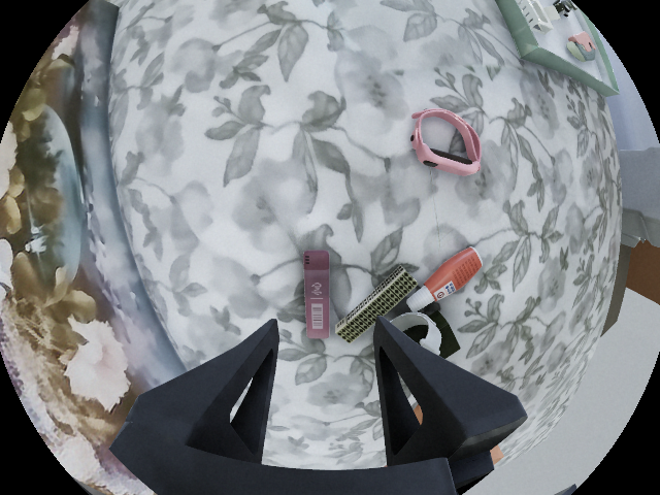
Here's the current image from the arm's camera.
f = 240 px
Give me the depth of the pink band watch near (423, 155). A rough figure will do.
16 cm
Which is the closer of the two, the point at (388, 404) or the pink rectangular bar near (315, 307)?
The point at (388, 404)
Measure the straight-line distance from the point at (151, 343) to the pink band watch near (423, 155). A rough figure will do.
31 cm
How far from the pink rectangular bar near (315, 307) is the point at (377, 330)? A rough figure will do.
10 cm
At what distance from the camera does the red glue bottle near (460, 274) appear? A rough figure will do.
18 cm
